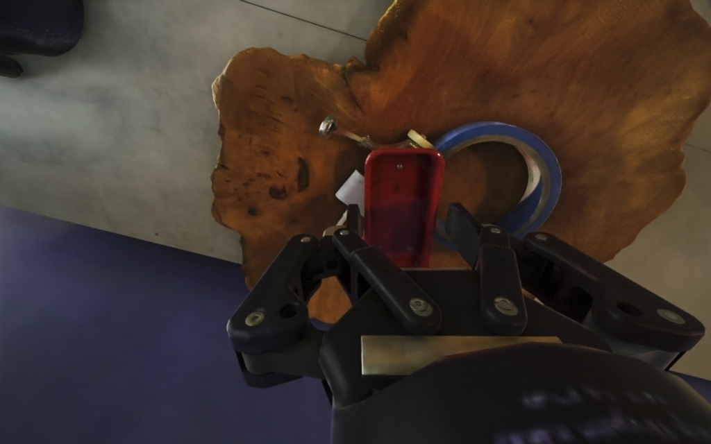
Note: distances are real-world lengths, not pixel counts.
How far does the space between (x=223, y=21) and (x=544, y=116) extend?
0.23 m

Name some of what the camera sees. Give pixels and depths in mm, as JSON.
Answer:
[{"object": "red cart", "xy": [400, 171], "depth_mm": 169}]

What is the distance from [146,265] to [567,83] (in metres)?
0.39

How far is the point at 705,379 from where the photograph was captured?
1.030 feet

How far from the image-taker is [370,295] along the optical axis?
3.39 inches

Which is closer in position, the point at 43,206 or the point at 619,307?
the point at 619,307

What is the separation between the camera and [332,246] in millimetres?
120

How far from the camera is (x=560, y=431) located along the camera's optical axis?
29mm

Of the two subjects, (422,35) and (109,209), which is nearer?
(422,35)

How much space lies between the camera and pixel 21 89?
0.20 metres

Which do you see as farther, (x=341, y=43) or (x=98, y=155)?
(x=98, y=155)

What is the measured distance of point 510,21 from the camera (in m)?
0.13

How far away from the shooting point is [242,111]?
0.489 ft

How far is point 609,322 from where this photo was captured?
0.08 metres

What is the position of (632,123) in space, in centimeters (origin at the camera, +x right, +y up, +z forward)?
(16.4, 5.8, 14.6)

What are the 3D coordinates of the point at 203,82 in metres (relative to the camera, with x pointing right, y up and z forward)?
(-0.115, 0.106, 0.186)

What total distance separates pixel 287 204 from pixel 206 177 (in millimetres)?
89

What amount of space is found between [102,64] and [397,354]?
0.28 metres
